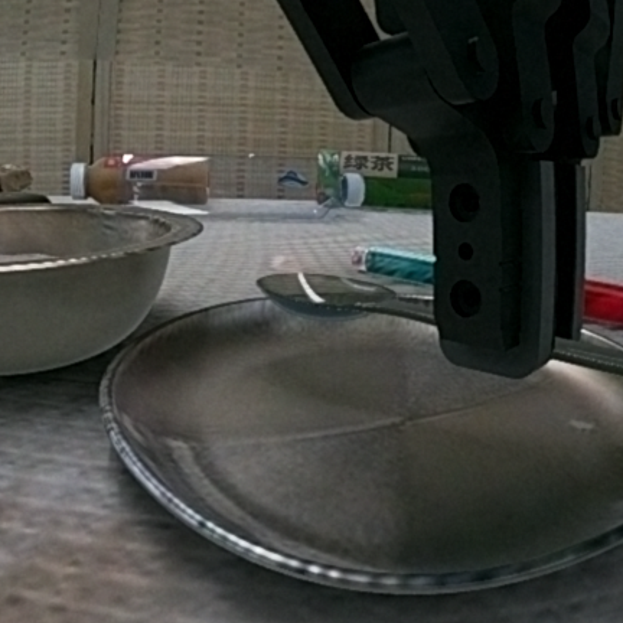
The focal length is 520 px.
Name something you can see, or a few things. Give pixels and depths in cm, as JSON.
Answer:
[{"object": "clear plastic bottle", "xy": [225, 189], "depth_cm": 44.7}, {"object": "gray spoon", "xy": [589, 356], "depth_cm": 8.2}, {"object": "metal bowl", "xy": [41, 306], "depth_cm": 11.5}]

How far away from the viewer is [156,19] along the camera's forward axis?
2.214ft

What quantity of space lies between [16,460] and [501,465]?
0.10 m

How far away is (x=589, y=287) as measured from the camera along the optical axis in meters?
0.20

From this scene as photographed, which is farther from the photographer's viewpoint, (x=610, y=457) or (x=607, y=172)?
(x=607, y=172)

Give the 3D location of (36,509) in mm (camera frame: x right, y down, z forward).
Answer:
(-48, 38, 81)

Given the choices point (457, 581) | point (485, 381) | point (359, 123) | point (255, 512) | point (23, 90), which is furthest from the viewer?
point (359, 123)

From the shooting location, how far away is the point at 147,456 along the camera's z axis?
3.60 inches

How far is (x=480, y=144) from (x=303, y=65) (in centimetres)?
77.0

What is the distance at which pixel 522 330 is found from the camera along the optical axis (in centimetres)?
8.5

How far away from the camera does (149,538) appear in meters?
0.08

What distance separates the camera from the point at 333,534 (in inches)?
3.33

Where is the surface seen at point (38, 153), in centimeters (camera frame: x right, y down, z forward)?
(-41.2, -22.8, 68.5)

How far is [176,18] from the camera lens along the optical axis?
0.68 metres

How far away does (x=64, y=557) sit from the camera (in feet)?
0.24

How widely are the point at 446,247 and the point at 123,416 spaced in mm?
69

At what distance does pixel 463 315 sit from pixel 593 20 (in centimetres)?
6.1
